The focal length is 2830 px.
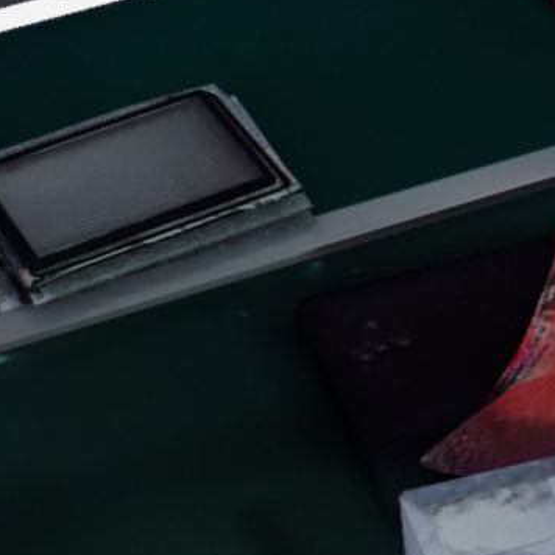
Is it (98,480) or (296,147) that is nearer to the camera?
(98,480)

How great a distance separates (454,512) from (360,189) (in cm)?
55.5

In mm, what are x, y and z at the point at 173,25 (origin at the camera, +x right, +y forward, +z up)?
(-105, 2857, 254)

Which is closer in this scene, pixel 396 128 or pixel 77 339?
pixel 77 339

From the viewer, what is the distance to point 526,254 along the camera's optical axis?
2.527m

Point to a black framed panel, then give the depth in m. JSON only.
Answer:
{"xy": [30, 192], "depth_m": 2.575}

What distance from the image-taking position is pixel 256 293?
2.540m

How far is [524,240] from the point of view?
2.542 metres

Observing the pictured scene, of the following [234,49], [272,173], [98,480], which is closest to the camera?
[98,480]

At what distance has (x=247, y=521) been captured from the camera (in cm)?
232.6

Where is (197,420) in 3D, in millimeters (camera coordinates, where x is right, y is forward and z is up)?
(-68, 2420, -121)

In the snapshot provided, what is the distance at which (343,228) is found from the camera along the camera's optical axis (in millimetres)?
2589

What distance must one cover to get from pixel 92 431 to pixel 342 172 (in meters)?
0.402

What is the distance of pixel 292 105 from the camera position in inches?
108.16

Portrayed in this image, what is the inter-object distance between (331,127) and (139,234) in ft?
0.910

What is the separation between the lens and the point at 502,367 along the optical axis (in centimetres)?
241.6

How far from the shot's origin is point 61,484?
237.0 cm

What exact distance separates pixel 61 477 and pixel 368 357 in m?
0.282
